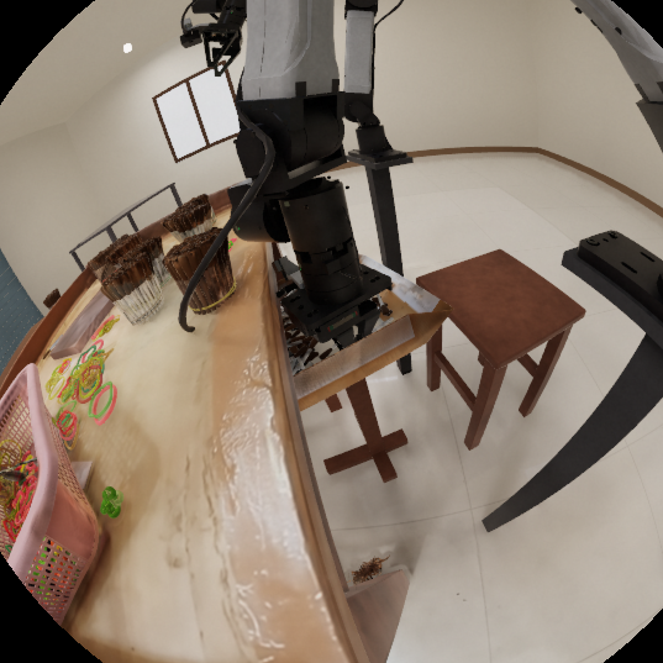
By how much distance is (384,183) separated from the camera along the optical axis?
1.889ft

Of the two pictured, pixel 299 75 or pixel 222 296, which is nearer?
pixel 299 75

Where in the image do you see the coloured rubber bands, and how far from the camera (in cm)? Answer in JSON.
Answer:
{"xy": [96, 359], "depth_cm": 23.3}

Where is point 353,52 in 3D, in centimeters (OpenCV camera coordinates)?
(2.9, -54.5, 37.3)

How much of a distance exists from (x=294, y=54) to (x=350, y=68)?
0.44m

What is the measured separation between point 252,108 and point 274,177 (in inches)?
2.28

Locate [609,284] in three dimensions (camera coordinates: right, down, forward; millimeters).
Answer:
(184, -31, 125)

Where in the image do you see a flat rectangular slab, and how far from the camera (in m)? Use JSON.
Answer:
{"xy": [93, 317], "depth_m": 0.310}

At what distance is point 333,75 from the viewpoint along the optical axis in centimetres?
15.4

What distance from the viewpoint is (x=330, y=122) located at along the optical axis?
0.18 metres

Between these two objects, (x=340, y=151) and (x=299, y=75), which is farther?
(x=340, y=151)

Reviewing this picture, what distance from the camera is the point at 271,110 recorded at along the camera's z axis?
0.499 feet

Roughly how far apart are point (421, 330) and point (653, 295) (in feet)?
0.79

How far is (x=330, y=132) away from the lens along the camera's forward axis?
187mm

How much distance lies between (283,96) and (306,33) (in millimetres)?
50

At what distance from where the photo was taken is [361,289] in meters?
0.28

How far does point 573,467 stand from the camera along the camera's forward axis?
0.22 m

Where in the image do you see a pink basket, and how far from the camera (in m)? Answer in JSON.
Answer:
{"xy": [56, 459], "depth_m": 0.087}

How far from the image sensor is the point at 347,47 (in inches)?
14.45

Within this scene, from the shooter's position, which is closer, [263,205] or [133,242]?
[263,205]
